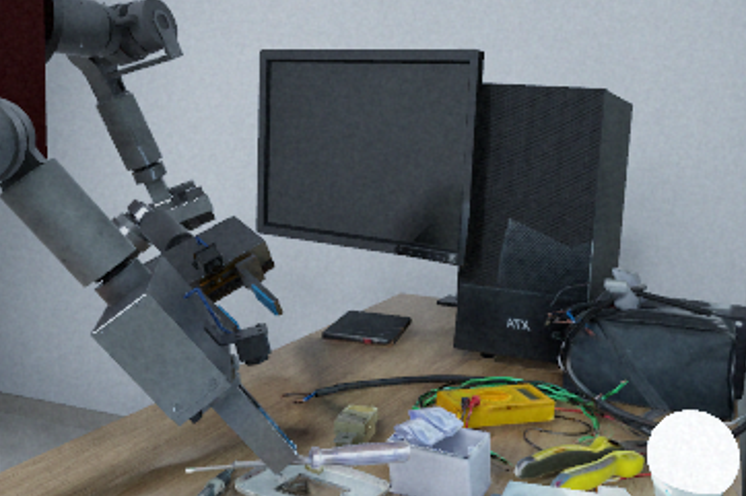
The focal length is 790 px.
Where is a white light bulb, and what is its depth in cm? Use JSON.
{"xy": [703, 468], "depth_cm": 52.3}
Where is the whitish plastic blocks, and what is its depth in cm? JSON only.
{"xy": [433, 420], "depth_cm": 74.7}
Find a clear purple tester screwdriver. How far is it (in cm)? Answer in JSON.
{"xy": [400, 447], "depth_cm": 63.9}
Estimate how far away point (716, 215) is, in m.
1.997
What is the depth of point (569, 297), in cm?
111.7
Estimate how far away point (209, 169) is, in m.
2.434
